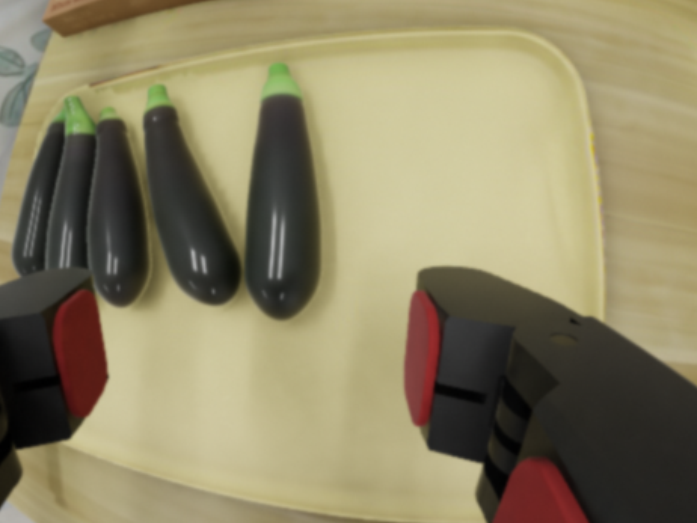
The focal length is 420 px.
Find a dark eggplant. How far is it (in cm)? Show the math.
Position in the image: (285, 214)
Opposite edges: (249, 191), (319, 191)
Apparent span = 319 - 249 = 70 px
Actual span: about 3.9 cm
Depth = focal length * actual span / apparent span = 420 * 3.9 / 70 = 23.4 cm
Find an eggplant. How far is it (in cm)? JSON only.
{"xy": [112, 190], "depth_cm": 26.1}
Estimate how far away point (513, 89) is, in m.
0.226
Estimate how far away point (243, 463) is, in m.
0.252
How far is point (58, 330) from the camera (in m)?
0.094
